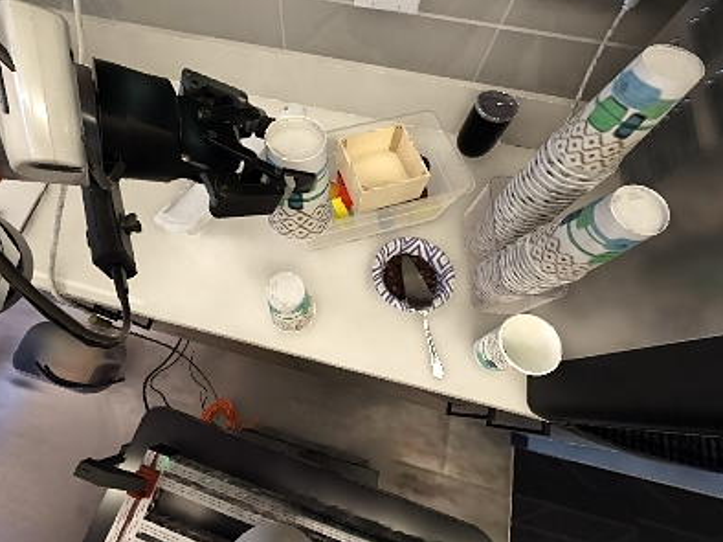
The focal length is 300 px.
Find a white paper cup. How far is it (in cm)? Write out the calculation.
Position in the image: (522, 355)
Edge pixels: (516, 314), (516, 370)
Span in the image = 370 - 314 = 56 px
True span ≈ 8.6 cm
Distance = focal length * true span / span in the image = 300 * 8.6 / 56 = 46.1 cm
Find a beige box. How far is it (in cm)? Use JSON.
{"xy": [367, 179], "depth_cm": 61.0}
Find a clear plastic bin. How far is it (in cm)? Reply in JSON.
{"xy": [446, 160], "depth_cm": 57.6}
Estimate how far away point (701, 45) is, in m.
0.366
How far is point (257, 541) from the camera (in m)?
0.390
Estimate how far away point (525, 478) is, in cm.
122.9
